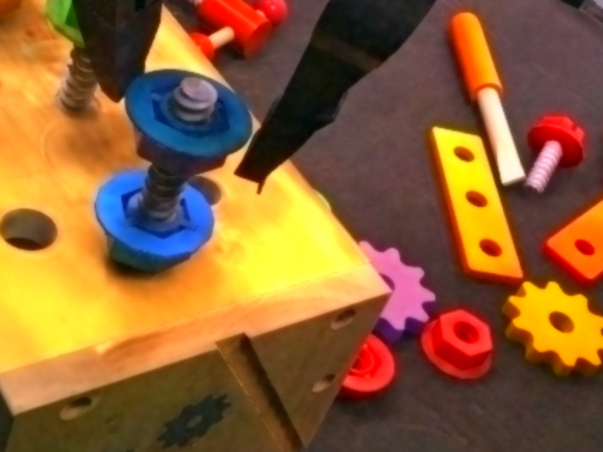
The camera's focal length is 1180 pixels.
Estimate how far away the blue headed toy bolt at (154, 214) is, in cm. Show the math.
Real size ≈ 3.0 cm
Edges: (139, 170), (172, 267)
Size in the image = √((172 − 139)² + (267 − 170)²) = 102 px
Distance from the camera = focal length × real size ÷ size in the image = 1180 × 3.0 ÷ 102 = 34.7 cm
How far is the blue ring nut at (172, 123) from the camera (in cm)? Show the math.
Real size ≈ 3.1 cm
Edges: (133, 133), (245, 105)
Size in the image = √((245 − 133)² + (133 − 105)²) = 115 px
Distance from the camera = focal length × real size ÷ size in the image = 1180 × 3.1 ÷ 115 = 31.8 cm
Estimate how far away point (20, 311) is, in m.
0.311
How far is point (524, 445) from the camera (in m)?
0.511
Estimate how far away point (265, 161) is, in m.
0.303
